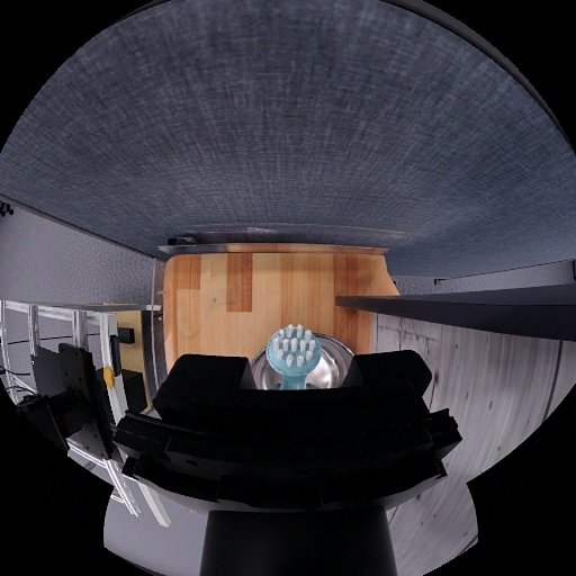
Does the gap between the lens and the light blue brush near (x=299, y=348) exceed 10 centimetres? Write 1 for yes and 0 for no.
Answer: 1
What's the depth to point (x=323, y=380)? [centimeters] Use a full sentence.
Answer: Point (x=323, y=380) appears at a camera distance of 23.1 centimetres.
Between point (x=347, y=323) and the light blue brush near (x=299, y=348), what's the distance? [centimeters] Use a full sentence.
Answer: The 3D distance between point (x=347, y=323) and the light blue brush near (x=299, y=348) comes to 9.8 centimetres.
In this picture, how far from the camera is point (x=185, y=308)? [centimeters] Use a full sentence.
Answer: The distance between the lens and point (x=185, y=308) is 23.0 centimetres.
Depth reading at point (x=333, y=263)? [centimeters] Use a full sentence.
Answer: Measured from the camera, point (x=333, y=263) is 24.2 centimetres away.
does the camera sit more than 20 centimetres from point (x=347, y=323)
Write 1 for yes and 0 for no.
Answer: 1
Between point (x=185, y=308) and point (x=261, y=371), what's the distance? [centimeters] Use a full sentence.
Answer: Taking depth into account, point (x=185, y=308) and point (x=261, y=371) are 11.2 centimetres apart.
